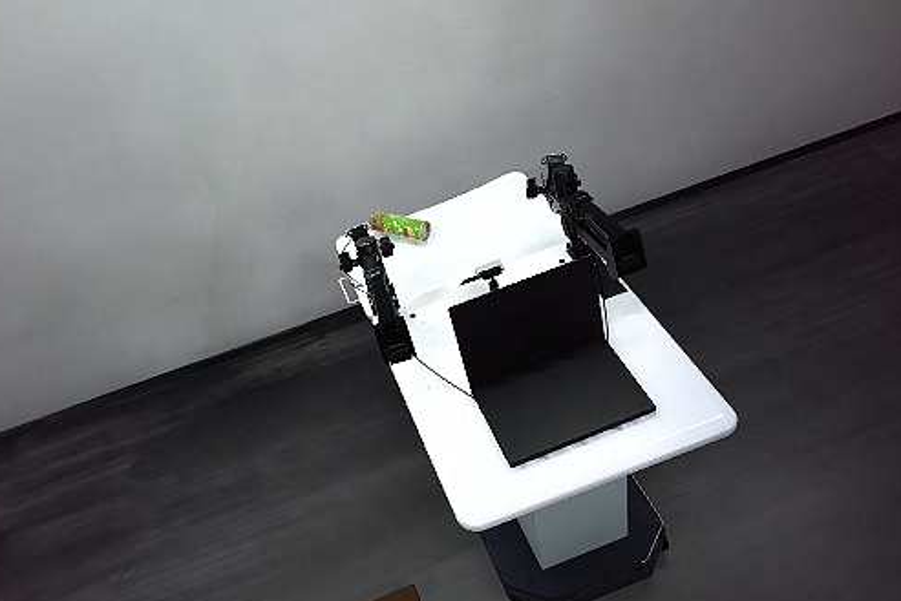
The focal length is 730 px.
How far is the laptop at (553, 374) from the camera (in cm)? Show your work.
True span ≈ 41.0 cm
Endpoints: (516, 281), (580, 441)
Span in the image = sqrt((580 - 516)^2 + (441 - 281)^2) = 172 px
Depth = focal length * true span / span in the image = 730 * 41.0 / 172 = 174.0 cm
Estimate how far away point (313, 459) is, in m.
2.815
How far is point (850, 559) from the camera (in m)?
2.171
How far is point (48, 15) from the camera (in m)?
2.168
